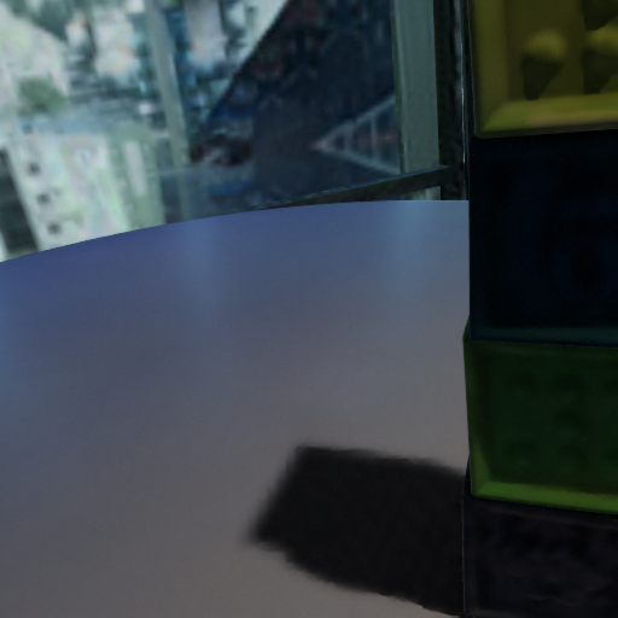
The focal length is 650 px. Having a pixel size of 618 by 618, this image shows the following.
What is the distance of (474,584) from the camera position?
215 millimetres

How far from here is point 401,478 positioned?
29.1 cm

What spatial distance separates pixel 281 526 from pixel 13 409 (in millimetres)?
202

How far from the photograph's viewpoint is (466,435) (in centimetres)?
31.3

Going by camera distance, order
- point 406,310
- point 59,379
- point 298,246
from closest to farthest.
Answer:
point 59,379, point 406,310, point 298,246

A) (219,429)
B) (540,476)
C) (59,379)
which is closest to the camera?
(540,476)

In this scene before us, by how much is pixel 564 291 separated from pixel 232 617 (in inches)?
6.47

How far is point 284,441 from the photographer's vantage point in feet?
1.071

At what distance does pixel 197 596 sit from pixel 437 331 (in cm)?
22.7

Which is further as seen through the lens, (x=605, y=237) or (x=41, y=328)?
(x=41, y=328)

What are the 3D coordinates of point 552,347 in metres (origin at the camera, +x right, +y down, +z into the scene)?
(0.064, 0.010, 0.172)

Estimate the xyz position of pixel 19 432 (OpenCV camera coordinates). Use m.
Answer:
(-0.161, 0.069, 0.364)

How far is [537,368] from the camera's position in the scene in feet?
0.584

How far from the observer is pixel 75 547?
277mm

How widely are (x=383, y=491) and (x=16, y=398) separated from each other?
241mm

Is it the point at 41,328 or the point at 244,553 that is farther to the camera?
the point at 41,328

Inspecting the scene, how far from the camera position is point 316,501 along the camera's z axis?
284 mm

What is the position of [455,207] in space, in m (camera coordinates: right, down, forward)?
(0.143, -0.099, 0.635)

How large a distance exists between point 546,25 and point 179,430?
0.271 m

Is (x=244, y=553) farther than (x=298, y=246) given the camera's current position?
No

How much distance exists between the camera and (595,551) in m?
0.194

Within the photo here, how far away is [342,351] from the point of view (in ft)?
1.319
